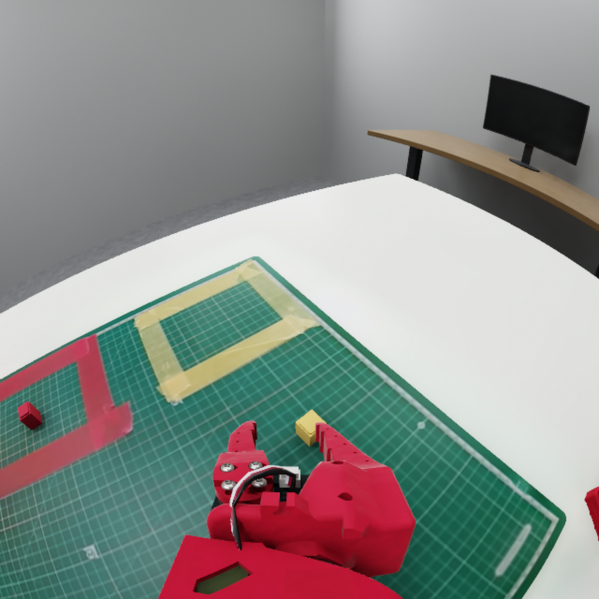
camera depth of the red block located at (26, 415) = 17.4 centimeters.
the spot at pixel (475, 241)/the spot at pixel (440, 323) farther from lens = The spot at pixel (475, 241).
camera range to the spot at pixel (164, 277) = 36.3 centimeters.
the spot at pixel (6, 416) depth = 18.4 centimeters.
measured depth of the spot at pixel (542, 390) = 22.2 centimeters.
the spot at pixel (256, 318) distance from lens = 30.2 centimeters.
